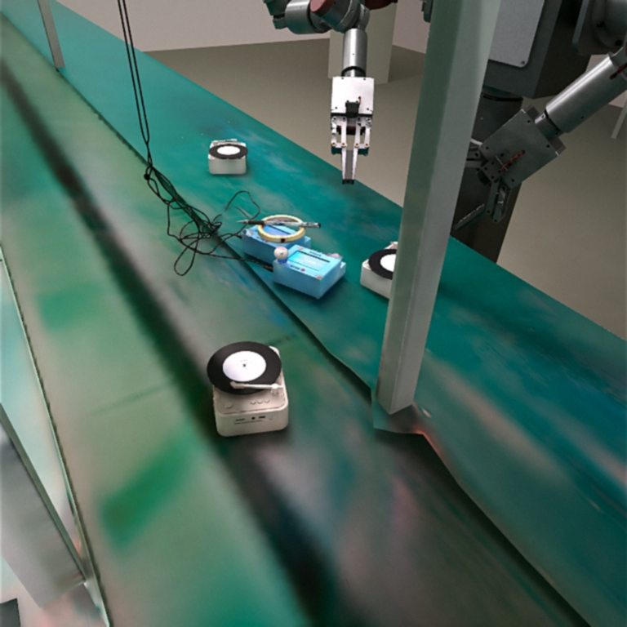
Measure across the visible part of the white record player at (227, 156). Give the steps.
Physical size ≈ 9.9 cm
Opposite edges: (208, 156), (246, 156)
Size in pixels = 246 − 208 = 38 px
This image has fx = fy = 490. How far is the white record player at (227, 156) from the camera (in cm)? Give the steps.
Depth = focal length × physical size ÷ size in pixels = 490 × 9.9 ÷ 38 = 127.7 cm
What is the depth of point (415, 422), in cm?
66.2
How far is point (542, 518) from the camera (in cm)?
56.0
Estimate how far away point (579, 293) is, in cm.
217.3
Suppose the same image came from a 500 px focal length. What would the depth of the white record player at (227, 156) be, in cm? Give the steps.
Depth = focal length × physical size ÷ size in pixels = 500 × 9.9 ÷ 38 = 130.3 cm
